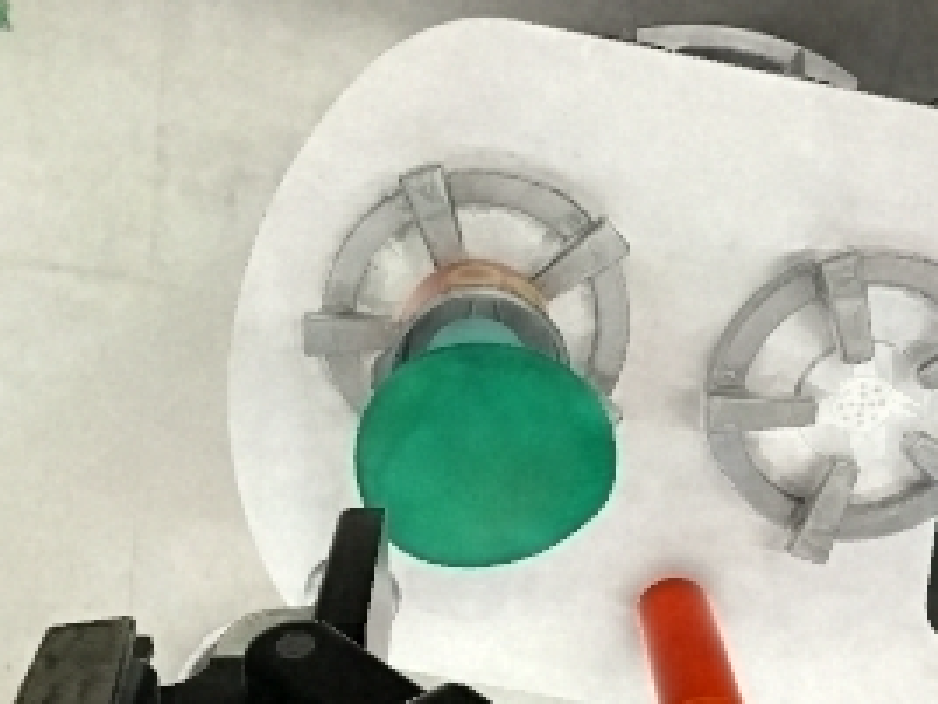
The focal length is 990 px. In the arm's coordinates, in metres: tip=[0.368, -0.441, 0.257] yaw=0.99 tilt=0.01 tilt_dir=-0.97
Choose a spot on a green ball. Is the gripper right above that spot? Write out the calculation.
Green ball: pixel (435, 439)
Spot straight below the gripper: (540, 252)
Offset right in the image: about -0.038 m
Offset up in the image: about -0.012 m
Image right, in the arm's axes = (cos(yaw), sin(yaw)) = (cos(0.99), sin(0.99)) = (0.549, 0.836)
Image up, in the arm's axes = (-sin(yaw), cos(yaw)) = (-0.836, 0.549)
Move = offset right * image right + offset up * image up = -0.038 * (0.549, 0.836) + (-0.012) * (-0.836, 0.549) = (-0.011, -0.038) m
Goal = tip + move = (0.368, -0.441) + (-0.011, -0.038) = (0.357, -0.479) m
Length of the move = sqrt((-0.011)^2 + (-0.038)^2) = 0.040 m
Lined up (within 0.02 m)? 0.040 >= 0.02, so no
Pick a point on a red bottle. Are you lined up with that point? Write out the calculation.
Red bottle: pixel (694, 677)
Spot straight below the gripper: (540, 252)
Offset right in the image: about 0.057 m
Offset up in the image: about -0.159 m
Image right, in the arm's axes = (cos(yaw), sin(yaw)) = (cos(0.99), sin(0.99)) = (0.549, 0.836)
Image up, in the arm's axes = (-sin(yaw), cos(yaw)) = (-0.836, 0.549)
Move = offset right * image right + offset up * image up = 0.057 * (0.549, 0.836) + (-0.159) * (-0.836, 0.549) = (0.164, -0.040) m
Goal = tip + move = (0.368, -0.441) + (0.164, -0.040) = (0.532, -0.481) m
Length of the move = sqrt(0.164^2 + (-0.040)^2) = 0.169 m
Lined up (within 0.02 m)? 0.169 >= 0.02, so no
